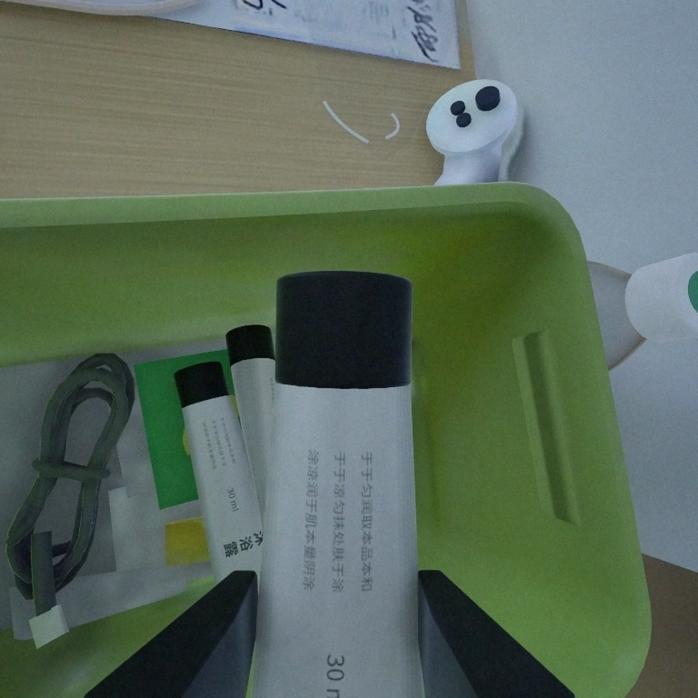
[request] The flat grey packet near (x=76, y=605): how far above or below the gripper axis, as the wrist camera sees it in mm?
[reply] down by 103
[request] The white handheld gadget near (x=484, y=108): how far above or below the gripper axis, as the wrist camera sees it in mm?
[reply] up by 161
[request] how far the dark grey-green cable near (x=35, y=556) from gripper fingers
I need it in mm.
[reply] 192
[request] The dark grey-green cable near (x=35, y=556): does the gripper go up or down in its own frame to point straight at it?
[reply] down
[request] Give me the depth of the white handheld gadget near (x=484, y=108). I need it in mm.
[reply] 315
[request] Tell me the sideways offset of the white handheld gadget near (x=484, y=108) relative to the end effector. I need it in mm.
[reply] right by 93
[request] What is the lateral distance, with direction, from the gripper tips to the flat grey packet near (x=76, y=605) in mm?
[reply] left by 128
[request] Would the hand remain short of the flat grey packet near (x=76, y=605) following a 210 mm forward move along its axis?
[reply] Nope.
